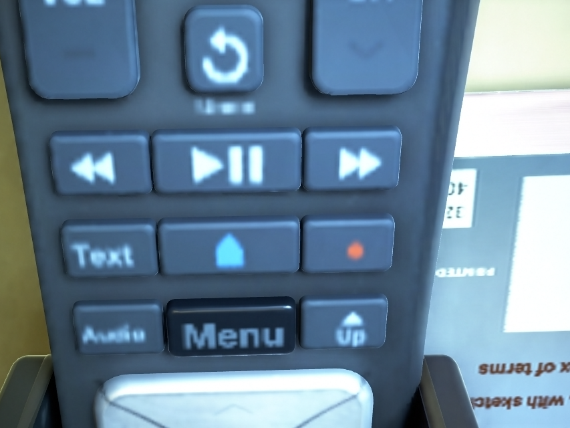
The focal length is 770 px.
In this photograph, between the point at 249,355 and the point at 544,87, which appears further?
the point at 544,87

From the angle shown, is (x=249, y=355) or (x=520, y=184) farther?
(x=520, y=184)

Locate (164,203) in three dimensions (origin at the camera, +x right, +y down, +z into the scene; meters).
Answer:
(-0.013, -0.001, 0.081)

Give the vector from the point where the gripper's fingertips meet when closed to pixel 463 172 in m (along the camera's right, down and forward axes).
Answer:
(0.033, -0.033, 0.006)

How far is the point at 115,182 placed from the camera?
7.8 centimetres

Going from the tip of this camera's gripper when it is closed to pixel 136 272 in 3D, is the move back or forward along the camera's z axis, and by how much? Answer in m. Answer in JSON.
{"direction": "back", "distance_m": 0.028}

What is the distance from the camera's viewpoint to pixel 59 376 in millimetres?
91

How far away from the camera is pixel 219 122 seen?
7.8 cm

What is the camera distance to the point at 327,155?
0.257 ft

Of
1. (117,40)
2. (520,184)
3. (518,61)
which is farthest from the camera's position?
(518,61)

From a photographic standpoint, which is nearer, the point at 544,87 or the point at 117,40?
the point at 117,40

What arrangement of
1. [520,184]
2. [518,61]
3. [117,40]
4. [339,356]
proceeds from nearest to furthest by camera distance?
[117,40] < [339,356] < [520,184] < [518,61]

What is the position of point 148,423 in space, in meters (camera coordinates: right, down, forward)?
(-0.017, 0.026, 0.094)

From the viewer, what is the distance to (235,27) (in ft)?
0.236

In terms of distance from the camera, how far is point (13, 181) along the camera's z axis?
151mm

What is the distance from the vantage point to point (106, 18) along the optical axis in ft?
0.232

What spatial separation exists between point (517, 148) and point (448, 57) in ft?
0.151

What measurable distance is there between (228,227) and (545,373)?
0.079 meters

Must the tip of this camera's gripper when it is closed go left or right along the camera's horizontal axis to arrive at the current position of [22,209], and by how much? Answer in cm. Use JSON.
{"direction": "left", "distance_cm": 4.6}

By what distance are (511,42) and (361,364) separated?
0.243 ft

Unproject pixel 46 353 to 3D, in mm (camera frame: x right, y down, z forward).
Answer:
(-53, 31, 170)

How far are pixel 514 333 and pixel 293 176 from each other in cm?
6.8

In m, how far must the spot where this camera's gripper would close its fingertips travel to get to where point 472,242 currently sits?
0.044

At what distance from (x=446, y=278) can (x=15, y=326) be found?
9.5 cm

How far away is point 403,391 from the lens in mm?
95

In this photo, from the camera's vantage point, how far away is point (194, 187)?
7.9cm
